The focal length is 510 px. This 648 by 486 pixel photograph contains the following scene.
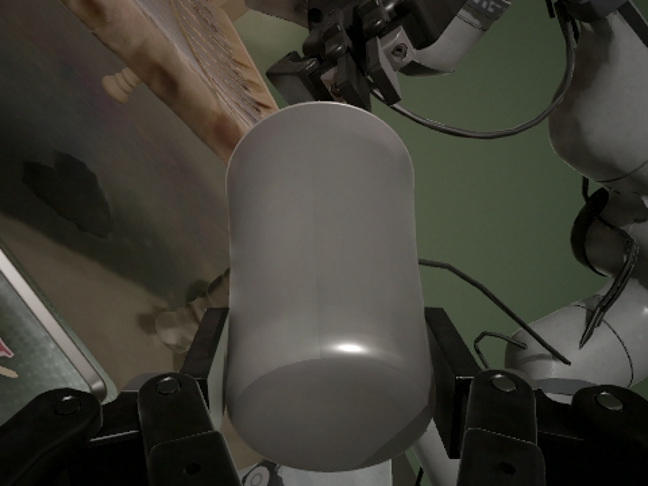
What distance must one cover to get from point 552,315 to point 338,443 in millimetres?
555

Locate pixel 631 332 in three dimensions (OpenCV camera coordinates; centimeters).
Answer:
(33.5, 9.8, 57.6)

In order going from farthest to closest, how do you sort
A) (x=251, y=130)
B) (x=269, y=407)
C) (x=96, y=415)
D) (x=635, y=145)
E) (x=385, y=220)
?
(x=635, y=145) > (x=251, y=130) > (x=385, y=220) > (x=269, y=407) > (x=96, y=415)

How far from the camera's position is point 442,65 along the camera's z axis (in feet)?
1.571

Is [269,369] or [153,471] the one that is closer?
[153,471]

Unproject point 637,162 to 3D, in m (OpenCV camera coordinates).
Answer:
(0.321, -0.082, 0.539)

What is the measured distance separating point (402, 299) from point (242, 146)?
93 millimetres

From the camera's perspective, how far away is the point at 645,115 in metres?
0.514

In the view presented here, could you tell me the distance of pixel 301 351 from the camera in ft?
0.369

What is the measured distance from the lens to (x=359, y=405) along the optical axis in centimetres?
11.9

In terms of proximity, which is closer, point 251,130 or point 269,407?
point 269,407

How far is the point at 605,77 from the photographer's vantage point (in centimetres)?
49.9

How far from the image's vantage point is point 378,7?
0.275 m

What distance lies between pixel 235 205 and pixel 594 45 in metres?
0.465

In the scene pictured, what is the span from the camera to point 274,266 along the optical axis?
13.4cm

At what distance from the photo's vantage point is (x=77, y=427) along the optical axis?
0.090m

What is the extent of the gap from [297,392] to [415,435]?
0.112 feet

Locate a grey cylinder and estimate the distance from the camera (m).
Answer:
[309, 362], 0.112 m
